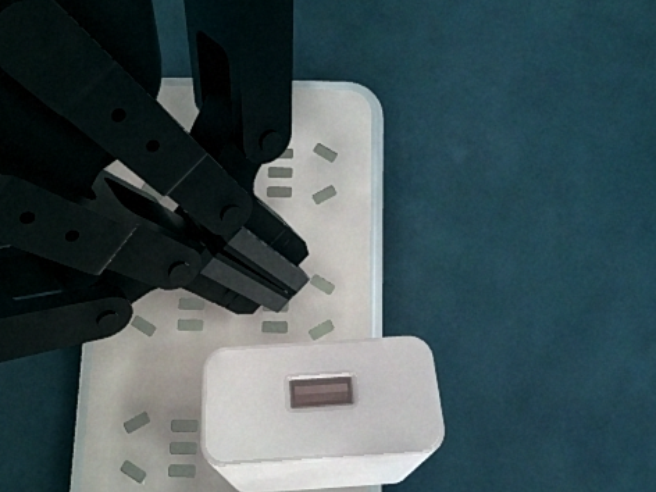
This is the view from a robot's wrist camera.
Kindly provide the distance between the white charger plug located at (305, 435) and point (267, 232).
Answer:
Approx. 5.4 cm
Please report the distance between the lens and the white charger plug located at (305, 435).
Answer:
Approx. 12.1 cm
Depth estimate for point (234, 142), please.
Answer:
Approx. 13.1 cm
